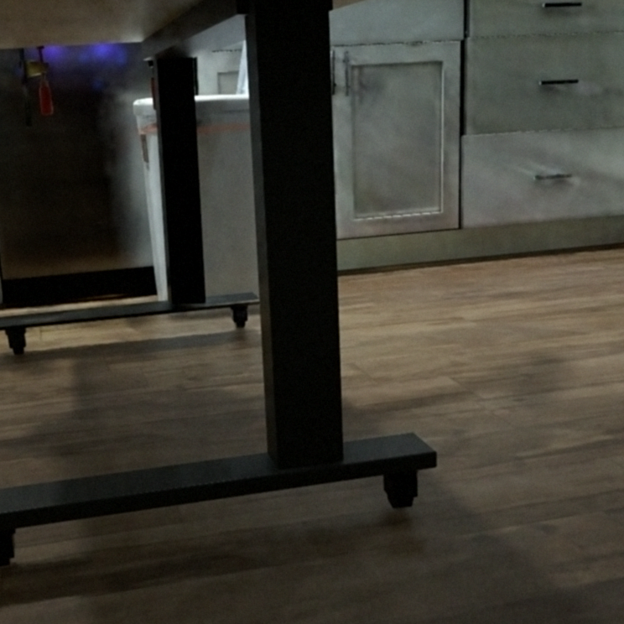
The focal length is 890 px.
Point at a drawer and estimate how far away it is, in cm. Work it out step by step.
Location: (491, 185)
Endpoints: (542, 131), (548, 221)
Size in pixels = √((548 - 542)² + (221 - 131)²) = 90 px
Actual size ≈ 29.6 cm
Depth = focal length · actual size / size in pixels = 890 · 29.6 / 90 = 292.7 cm
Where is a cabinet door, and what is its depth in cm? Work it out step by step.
Location: (382, 184)
Endpoints: (396, 43), (399, 232)
Size in pixels = √((399 - 396)² + (232 - 43)²) = 189 px
Actual size ≈ 57.9 cm
Depth = focal length · actual size / size in pixels = 890 · 57.9 / 189 = 272.7 cm
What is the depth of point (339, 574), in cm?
108.8
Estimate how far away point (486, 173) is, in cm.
285.4
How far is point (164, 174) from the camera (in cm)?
206.8
